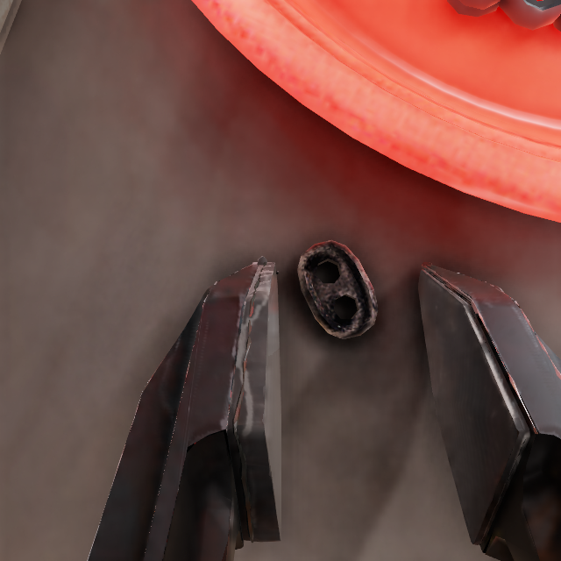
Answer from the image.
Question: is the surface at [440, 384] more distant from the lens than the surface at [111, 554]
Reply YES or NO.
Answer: YES

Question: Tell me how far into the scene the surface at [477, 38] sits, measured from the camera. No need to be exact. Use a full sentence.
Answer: The surface at [477, 38] appears at a camera distance of 11 cm.

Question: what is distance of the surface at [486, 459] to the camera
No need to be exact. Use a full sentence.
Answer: The range from the camera to the surface at [486, 459] is 6 cm.

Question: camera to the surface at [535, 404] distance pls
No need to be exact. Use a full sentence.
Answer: From the viewpoint of this photo, the surface at [535, 404] is 6 cm away.

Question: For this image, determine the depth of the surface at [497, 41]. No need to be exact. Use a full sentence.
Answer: Looking through the camera, the surface at [497, 41] is about 11 cm away.

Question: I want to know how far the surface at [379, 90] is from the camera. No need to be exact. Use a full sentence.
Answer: From where the picture was taken, the surface at [379, 90] is about 8 cm away.

